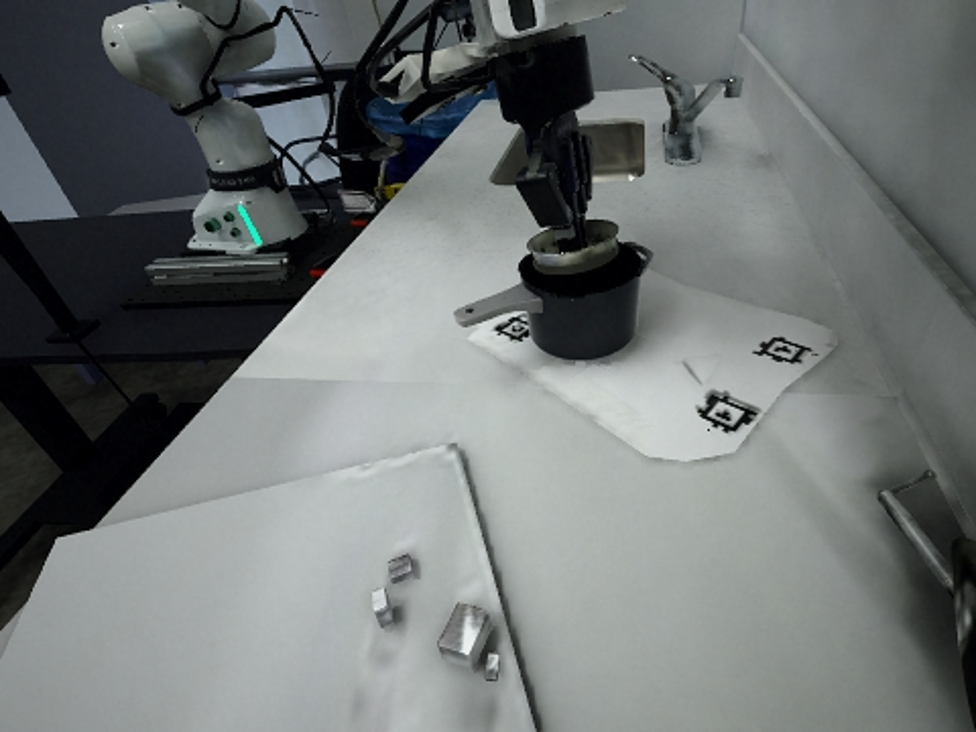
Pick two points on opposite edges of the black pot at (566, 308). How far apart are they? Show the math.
Physical span ≈ 16.8 cm
Opposite edges: (455, 318), (640, 297)
Apparent span = √((640 - 455)² + (318 - 297)²) = 186 px
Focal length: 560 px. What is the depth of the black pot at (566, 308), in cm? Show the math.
Depth = focal length · physical span / apparent span = 560 · 16.8 / 186 = 50.6 cm
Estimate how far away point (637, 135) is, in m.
1.213
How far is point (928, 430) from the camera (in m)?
0.413
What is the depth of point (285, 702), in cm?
30.6
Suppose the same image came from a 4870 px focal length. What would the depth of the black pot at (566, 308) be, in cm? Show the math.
Depth = focal length · physical span / apparent span = 4870 · 16.8 / 186 = 439.9 cm
